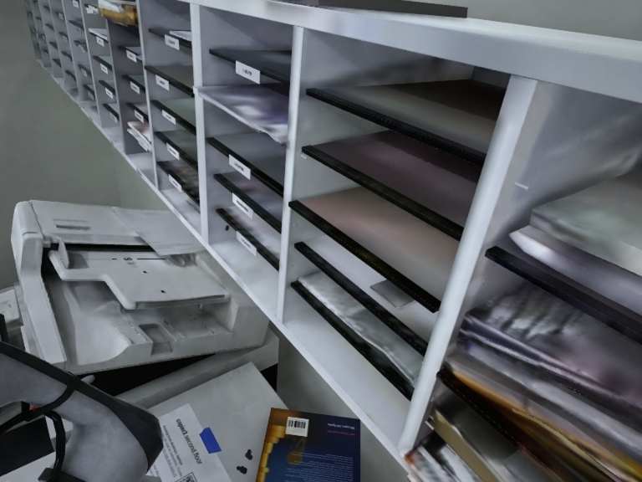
Q1. what is distance between the mail at pixel x=272, y=113 and the spot at x=50, y=414
Answer in millimetres.
A1. Roughly 427 millimetres.

Q2. Kindly provide the distance between the spot at x=313, y=302 and the spot at x=355, y=103. Answer in millimetres.
A2. It comes to 254 millimetres.

Q3. What's the camera's distance to the mail at pixel x=272, y=113, in millimetres?
A3. About 569 millimetres from the camera.

Q4. What's the range from the camera to the spot at x=282, y=313, in millimetres?
A4. Close to 607 millimetres.

